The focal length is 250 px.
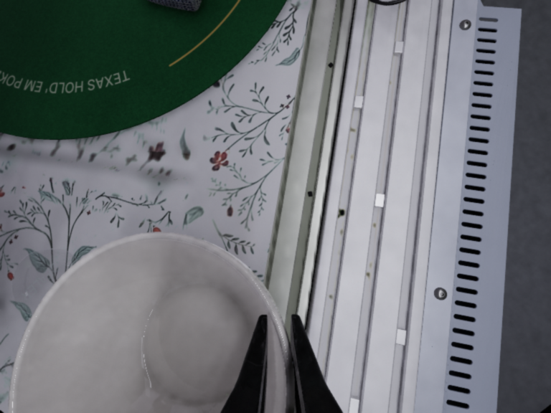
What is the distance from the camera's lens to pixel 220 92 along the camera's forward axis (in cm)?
24.4

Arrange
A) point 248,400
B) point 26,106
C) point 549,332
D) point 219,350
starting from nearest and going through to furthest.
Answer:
1. point 248,400
2. point 219,350
3. point 26,106
4. point 549,332

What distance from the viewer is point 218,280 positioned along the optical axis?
0.152m

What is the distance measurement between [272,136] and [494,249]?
0.699 ft

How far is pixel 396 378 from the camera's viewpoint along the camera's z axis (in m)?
0.206

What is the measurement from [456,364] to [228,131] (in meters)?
0.276

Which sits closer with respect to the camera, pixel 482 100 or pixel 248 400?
pixel 248 400

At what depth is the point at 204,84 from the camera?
9.61 inches

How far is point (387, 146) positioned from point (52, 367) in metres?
0.271

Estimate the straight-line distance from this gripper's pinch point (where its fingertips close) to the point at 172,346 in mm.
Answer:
80

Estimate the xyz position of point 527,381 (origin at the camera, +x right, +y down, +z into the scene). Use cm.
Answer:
(84.0, 58.4, 84.1)

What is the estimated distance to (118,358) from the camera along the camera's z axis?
14.3 cm

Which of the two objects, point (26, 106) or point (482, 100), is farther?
point (26, 106)

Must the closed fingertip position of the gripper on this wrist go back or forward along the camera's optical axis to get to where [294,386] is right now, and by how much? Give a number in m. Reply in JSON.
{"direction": "back", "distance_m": 0.019}

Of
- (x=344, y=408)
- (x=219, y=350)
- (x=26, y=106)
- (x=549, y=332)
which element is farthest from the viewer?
(x=549, y=332)

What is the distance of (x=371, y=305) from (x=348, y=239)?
0.194 ft

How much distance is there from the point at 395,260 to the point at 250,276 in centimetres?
15.8

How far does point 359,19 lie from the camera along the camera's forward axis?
246 mm

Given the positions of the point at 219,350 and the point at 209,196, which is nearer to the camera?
the point at 219,350

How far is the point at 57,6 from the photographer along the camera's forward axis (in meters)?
0.272

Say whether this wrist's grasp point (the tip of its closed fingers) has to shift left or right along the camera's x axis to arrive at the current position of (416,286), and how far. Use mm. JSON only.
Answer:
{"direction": "right", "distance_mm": 115}

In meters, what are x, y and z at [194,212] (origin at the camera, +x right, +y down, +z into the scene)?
(-0.074, 0.006, 0.230)

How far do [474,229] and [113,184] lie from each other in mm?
327

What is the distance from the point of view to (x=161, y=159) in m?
0.240

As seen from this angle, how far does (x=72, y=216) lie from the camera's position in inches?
9.44

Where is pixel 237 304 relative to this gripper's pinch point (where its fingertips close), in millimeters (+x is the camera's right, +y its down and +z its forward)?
(-24, 7, 38)

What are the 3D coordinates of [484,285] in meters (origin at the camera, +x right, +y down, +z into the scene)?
(0.173, 0.065, 0.209)
